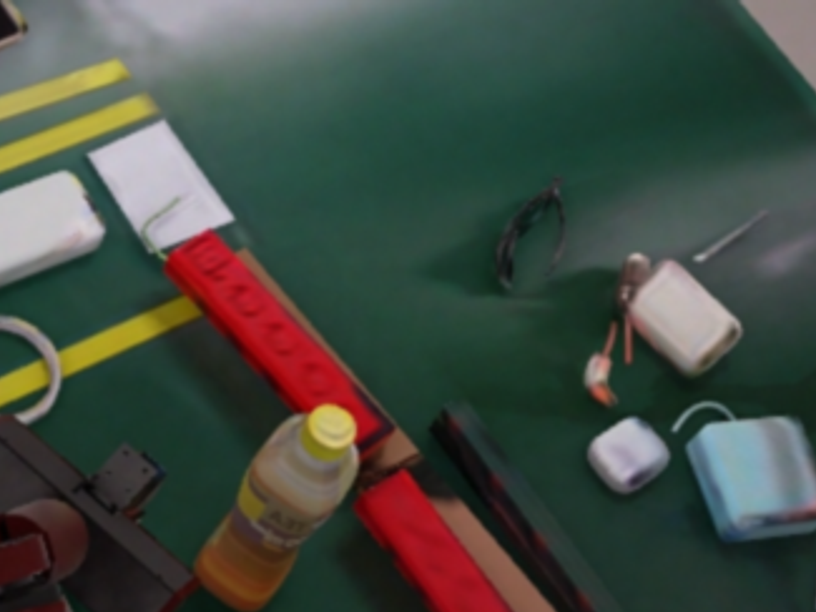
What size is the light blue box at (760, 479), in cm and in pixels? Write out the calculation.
Actual size ≈ 9.4 cm
Edges: (739, 421), (782, 536)
Size in pixels = √((782 − 739)² + (536 − 421)²) = 123 px
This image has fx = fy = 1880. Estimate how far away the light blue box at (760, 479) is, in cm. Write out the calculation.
Distance = focal length × actual size ÷ size in pixels = 1880 × 9.4 ÷ 123 = 143.7 cm
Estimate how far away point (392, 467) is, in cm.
139.9
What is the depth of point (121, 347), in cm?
141.3
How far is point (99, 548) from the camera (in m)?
1.095
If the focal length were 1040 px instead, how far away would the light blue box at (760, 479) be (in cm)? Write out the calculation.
Distance = focal length × actual size ÷ size in pixels = 1040 × 9.4 ÷ 123 = 79.5 cm
